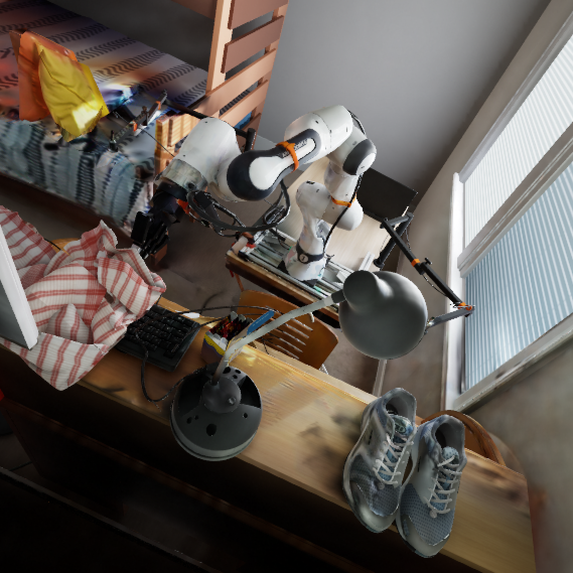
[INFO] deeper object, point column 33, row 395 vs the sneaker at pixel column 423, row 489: Point column 33, row 395.
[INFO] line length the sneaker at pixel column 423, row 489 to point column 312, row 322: 32.5 in.
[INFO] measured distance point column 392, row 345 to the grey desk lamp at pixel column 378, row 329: 1.3 in.
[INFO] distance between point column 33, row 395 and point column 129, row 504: 25.6 in.
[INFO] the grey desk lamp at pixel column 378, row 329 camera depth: 19.7 in.
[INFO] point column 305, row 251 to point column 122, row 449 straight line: 35.8 in.
